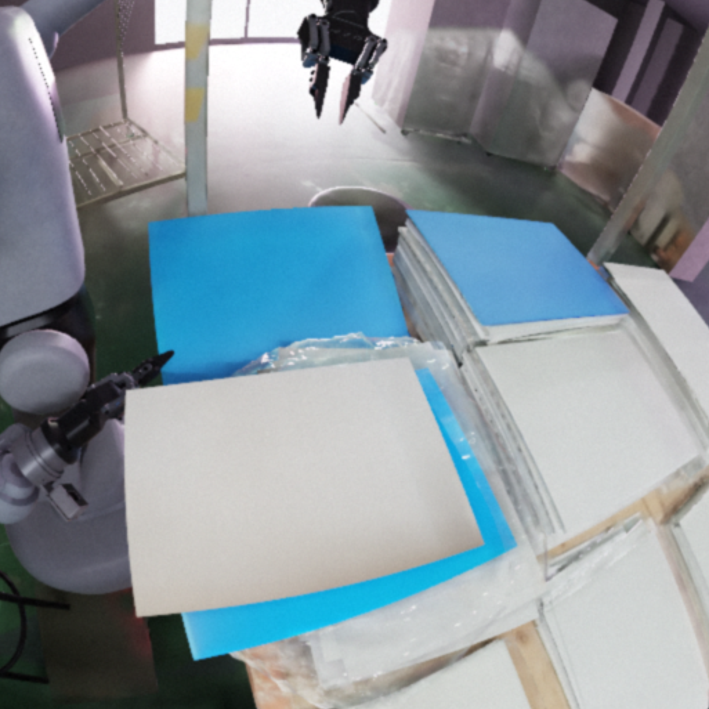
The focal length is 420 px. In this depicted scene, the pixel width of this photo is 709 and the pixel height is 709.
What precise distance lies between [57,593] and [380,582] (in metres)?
1.081

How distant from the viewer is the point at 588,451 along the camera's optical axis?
1.482 feet

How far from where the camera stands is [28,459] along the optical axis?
378mm

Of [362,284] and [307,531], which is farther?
[362,284]

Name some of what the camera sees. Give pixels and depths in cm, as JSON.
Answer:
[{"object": "blue sheet", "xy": [286, 290], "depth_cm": 57.6}, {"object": "off-white board", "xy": [205, 463], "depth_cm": 39.6}]

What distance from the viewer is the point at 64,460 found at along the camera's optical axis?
1.334 ft

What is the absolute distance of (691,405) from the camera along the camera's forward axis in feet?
1.756

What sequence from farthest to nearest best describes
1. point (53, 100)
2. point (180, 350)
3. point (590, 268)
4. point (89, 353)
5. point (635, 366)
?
point (590, 268)
point (635, 366)
point (89, 353)
point (180, 350)
point (53, 100)

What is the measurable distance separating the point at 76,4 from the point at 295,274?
1.818ft

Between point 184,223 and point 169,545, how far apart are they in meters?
0.437

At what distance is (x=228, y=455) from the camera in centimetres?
40.8

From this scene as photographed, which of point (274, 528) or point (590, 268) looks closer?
point (274, 528)

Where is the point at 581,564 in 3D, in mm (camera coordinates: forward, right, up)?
(462, 317, -276)

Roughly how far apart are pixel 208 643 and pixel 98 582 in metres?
0.696

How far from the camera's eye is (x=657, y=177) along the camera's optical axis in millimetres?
769

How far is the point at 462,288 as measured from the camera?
21.47 inches

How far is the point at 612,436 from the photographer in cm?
47.8

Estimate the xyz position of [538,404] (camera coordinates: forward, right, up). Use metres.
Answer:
(0.479, 0.227, -0.058)
